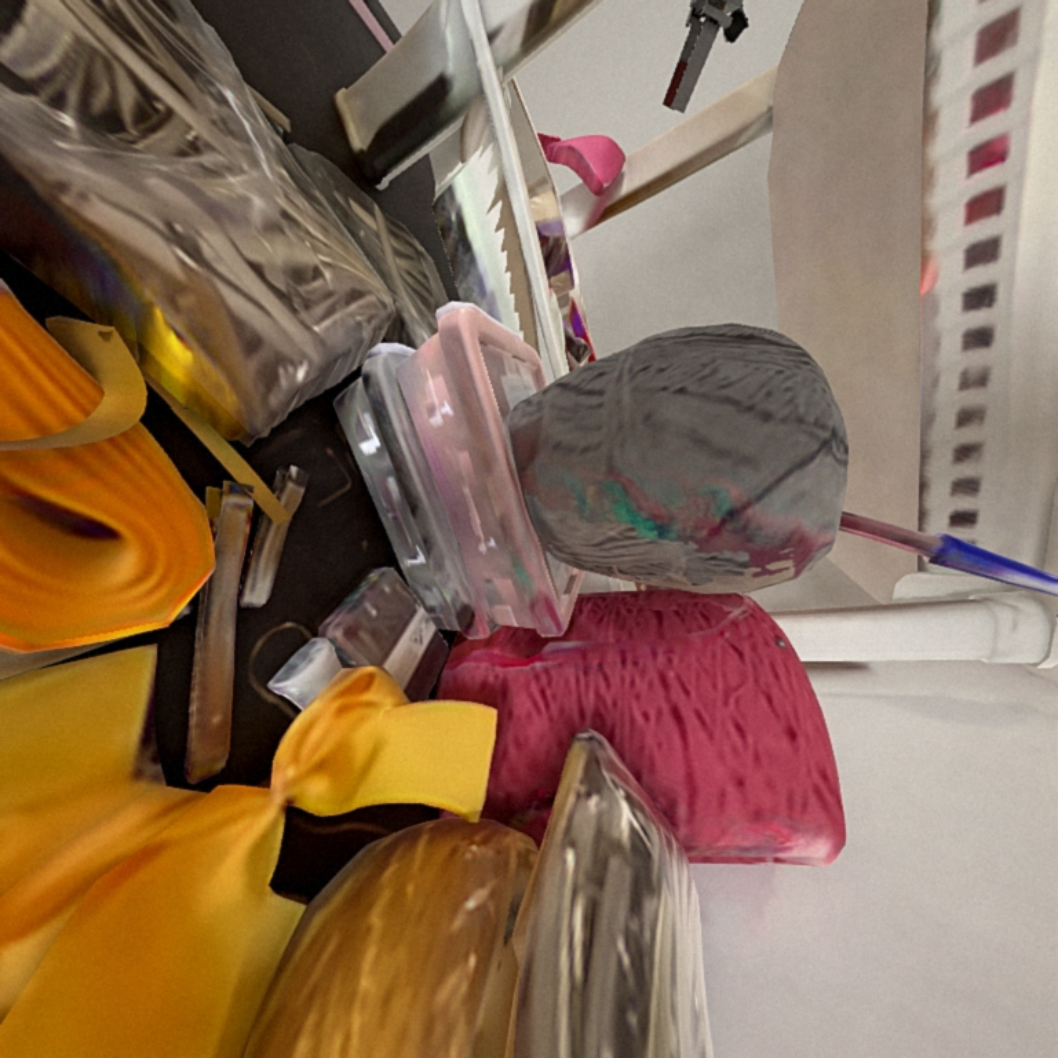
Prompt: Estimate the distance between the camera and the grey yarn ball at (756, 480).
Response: 8.3 centimeters

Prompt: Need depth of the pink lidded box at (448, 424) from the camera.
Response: 11.3 centimeters

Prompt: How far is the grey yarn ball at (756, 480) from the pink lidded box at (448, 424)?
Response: 9.8 centimeters

